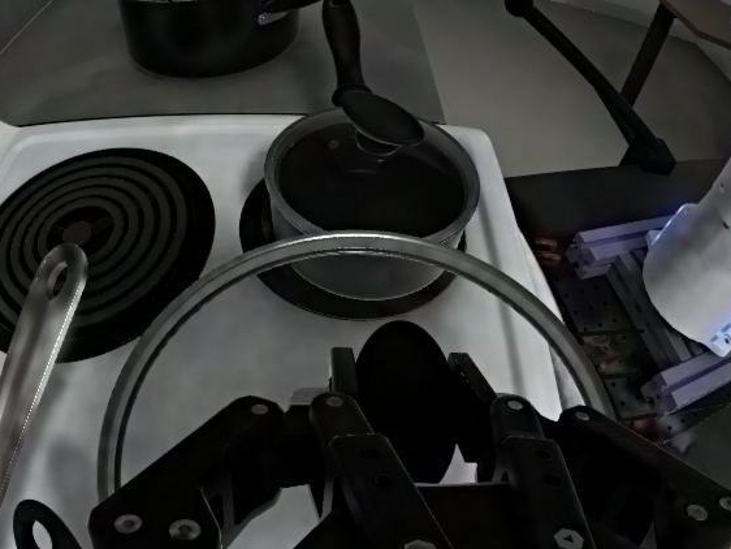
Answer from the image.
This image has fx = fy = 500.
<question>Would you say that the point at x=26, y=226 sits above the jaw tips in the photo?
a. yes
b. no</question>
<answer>a</answer>
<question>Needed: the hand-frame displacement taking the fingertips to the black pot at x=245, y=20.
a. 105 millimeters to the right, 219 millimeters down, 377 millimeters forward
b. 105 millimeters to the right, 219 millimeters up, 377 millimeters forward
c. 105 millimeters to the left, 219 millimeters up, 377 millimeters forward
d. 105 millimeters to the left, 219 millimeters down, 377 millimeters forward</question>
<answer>c</answer>
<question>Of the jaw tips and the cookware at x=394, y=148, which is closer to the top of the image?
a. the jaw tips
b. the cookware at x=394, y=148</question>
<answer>b</answer>
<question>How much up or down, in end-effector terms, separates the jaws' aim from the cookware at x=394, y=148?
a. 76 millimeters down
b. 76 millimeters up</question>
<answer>b</answer>
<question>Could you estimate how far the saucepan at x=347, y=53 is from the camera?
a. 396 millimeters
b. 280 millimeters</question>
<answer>a</answer>
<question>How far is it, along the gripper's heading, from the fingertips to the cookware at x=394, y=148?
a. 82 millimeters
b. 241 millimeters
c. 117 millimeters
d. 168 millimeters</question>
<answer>d</answer>
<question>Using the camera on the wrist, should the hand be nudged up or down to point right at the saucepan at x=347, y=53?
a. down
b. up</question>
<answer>b</answer>
